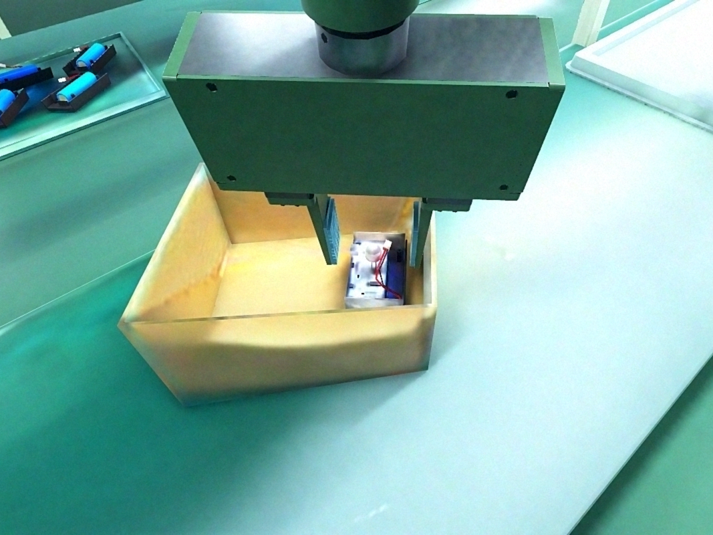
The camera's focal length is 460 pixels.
**Question:** Need to know the nearer one: the spot at x=697, y=237 or the spot at x=670, y=365.
**Answer:** the spot at x=670, y=365

**Question:** Identify the one closer to the camera: the spot at x=436, y=339 or the spot at x=311, y=232.
**Answer:** the spot at x=436, y=339

**Question:** What's the spatial distance between the spot at x=214, y=136 and the spot at x=697, y=237? Use millimetres. Spell it out.
**Answer:** four hundred thirty-four millimetres

**Question:** Looking at this photo, what's the depth of the spot at x=514, y=533? Use millimetres. Spell it out.
**Answer:** two hundred seventy-four millimetres

**Question:** Please report the distance between the lens and the spot at x=236, y=378. Use millimetres. Spell it out.
**Answer:** three hundred thirty millimetres

**Question:** Between the spot at x=311, y=232 and the spot at x=236, y=378, what's the distance? Use millimetres. Spell it out.
**Answer:** one hundred fifty-seven millimetres

